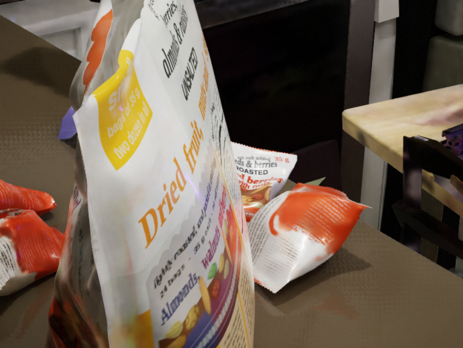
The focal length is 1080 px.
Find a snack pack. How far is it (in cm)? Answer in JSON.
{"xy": [276, 235], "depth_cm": 79.1}
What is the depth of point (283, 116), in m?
1.933
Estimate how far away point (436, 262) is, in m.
1.234
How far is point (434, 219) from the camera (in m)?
1.148
